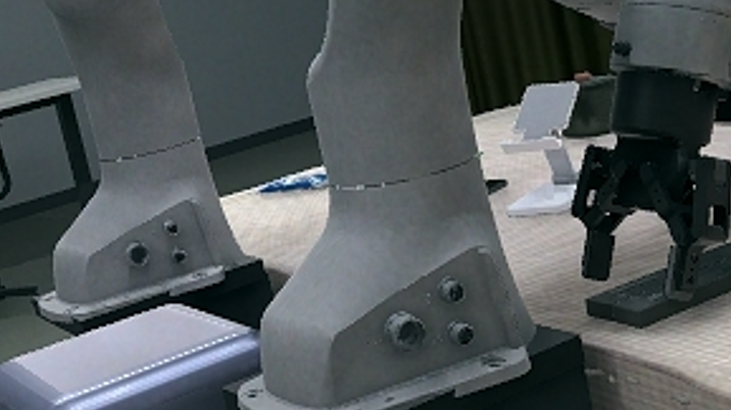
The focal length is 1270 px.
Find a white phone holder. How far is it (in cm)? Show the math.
Location: (555, 115)
Endpoints: (501, 149), (566, 149)
Size in pixels = 566 - 501 = 65 px
Physical size ~ 6.9 cm
Distance = focal length * physical size / size in pixels = 1270 * 6.9 / 65 = 134.8 cm
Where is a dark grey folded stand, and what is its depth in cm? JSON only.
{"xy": [646, 294], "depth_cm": 94.5}
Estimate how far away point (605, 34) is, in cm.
226.0
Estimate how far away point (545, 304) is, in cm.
102.7
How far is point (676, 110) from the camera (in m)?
0.92
